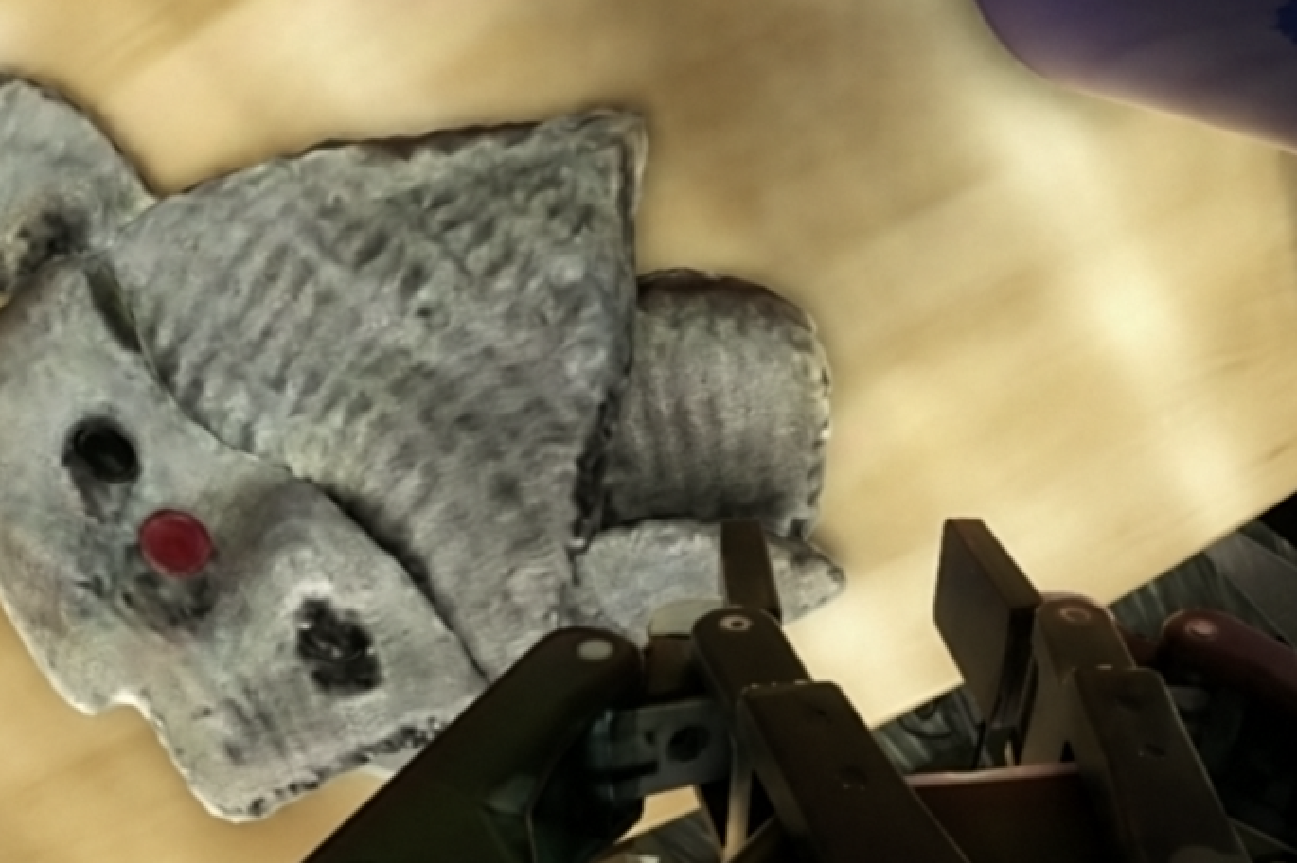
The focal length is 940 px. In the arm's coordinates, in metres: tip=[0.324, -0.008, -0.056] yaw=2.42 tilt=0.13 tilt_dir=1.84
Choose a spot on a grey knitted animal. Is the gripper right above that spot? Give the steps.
Grey knitted animal: at (243, 438)
Where the gripper would land: (790, 470)
Offset right in the picture ≈ -0.120 m
Offset up in the picture ≈ 0.013 m
Picture right, in the arm's axes = (cos(yaw), sin(yaw)) = (cos(2.42), sin(2.42)) = (-0.751, 0.661)
Picture up, in the arm's axes = (-sin(yaw), cos(yaw)) = (-0.661, -0.751)
Move = offset right × picture right + offset up × picture up = -0.120 × (-0.751, 0.661) + 0.013 × (-0.661, -0.751) = (0.082, -0.089) m
Goal = tip + move = (0.324, -0.008) + (0.082, -0.089) = (0.406, -0.097) m
Distance to move = √(0.082² + (-0.089)²) = 0.121 m
Lined up (within 0.02 m)? 0.121 ≥ 0.02, so no
